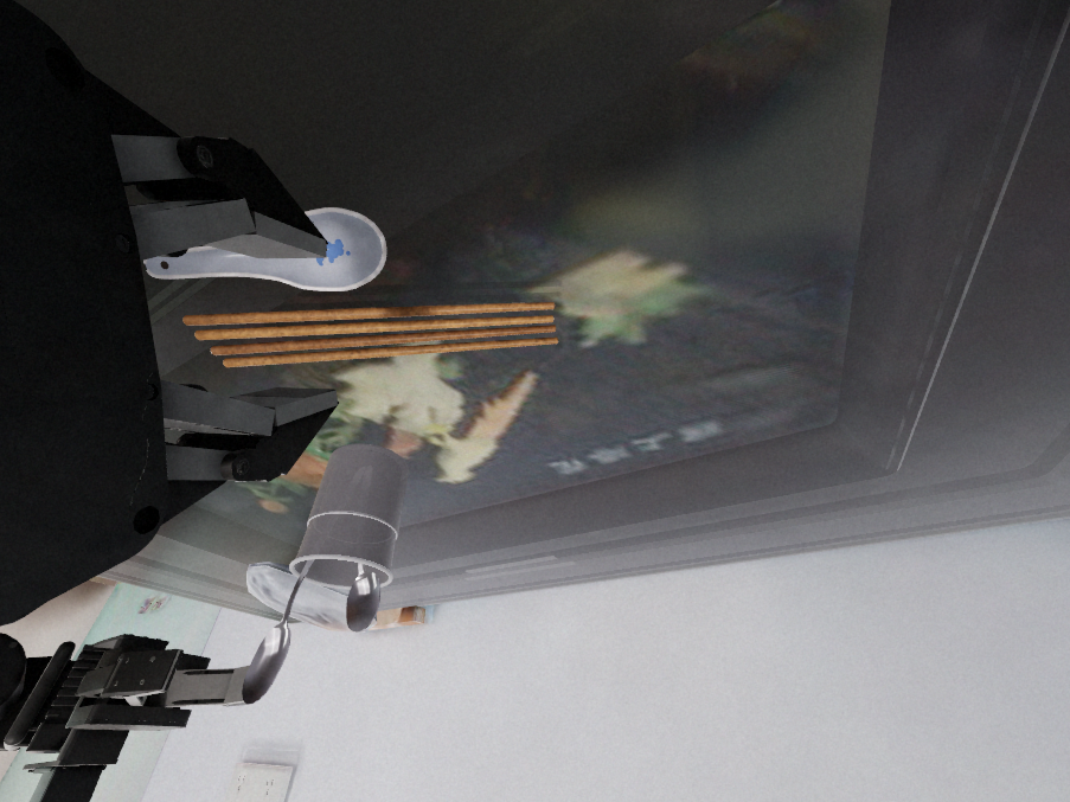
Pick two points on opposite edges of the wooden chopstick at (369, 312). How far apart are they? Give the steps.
Real size ≈ 23.8 cm
Endpoints: (182, 320), (554, 305)
Size in pixels = sqrt((554 - 182)^2 + (320 - 305)^2) = 372 px
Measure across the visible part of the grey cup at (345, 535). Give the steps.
Real size ≈ 13.1 cm
Endpoints: (338, 588), (360, 443)
Size in pixels = sqrt((360 - 338)^2 + (588 - 443)^2) = 147 px
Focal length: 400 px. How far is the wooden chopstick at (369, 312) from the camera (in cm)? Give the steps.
Distance = focal length * real size / size in pixels = 400 * 23.8 / 372 = 25.6 cm
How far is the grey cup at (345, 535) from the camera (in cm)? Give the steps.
Distance = focal length * real size / size in pixels = 400 * 13.1 / 147 = 35.6 cm
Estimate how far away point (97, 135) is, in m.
0.060
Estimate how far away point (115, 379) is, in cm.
6.4
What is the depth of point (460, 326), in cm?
25.8
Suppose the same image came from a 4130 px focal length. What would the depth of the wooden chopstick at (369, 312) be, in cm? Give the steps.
Distance = focal length * real size / size in pixels = 4130 * 23.8 / 372 = 264.2 cm
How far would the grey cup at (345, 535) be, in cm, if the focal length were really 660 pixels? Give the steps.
Distance = focal length * real size / size in pixels = 660 * 13.1 / 147 = 58.8 cm
